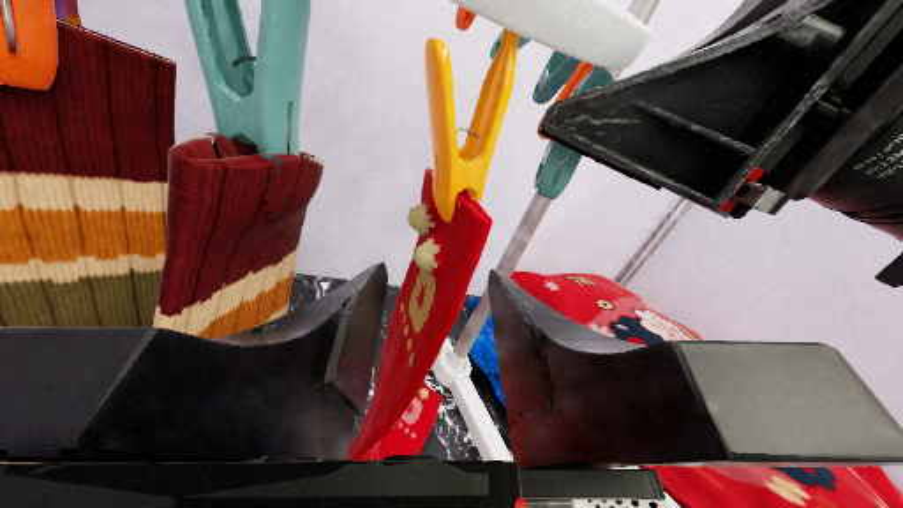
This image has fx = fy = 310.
1. how far till the fingertips are even with the white oval hanger located at (586, 53)
~1.7in
2. Which of point (549, 4) and point (835, 46) has the smaller distance to the fingertips?
point (549, 4)
3. Compute the lateral displacement of the white oval hanger located at (586, 53) from the center of the fingertips.
right 2.1in
4. In 3D, how far are the fingertips from point (595, 133)?
~3.7in
